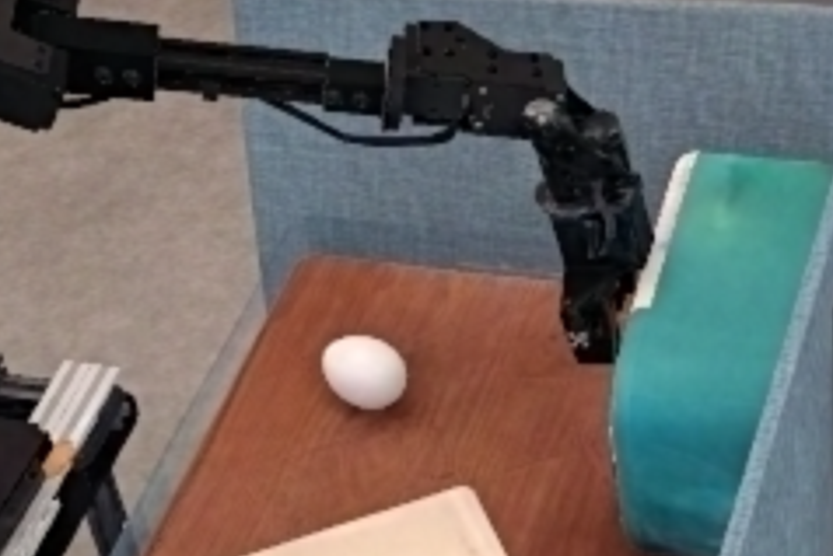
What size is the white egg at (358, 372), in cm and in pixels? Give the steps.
Real span ≈ 4.9 cm
Opposite edges: (325, 372), (406, 372)
Span in the image = 406 − 325 = 81 px
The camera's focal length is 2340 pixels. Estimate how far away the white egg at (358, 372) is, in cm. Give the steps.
Distance = focal length × real span ÷ span in the image = 2340 × 4.9 ÷ 81 = 141.6 cm
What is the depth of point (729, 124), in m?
1.503
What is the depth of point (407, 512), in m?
1.234
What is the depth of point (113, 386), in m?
1.461
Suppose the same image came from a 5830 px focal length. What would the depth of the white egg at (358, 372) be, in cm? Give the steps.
Distance = focal length × real span ÷ span in the image = 5830 × 4.9 ÷ 81 = 352.7 cm
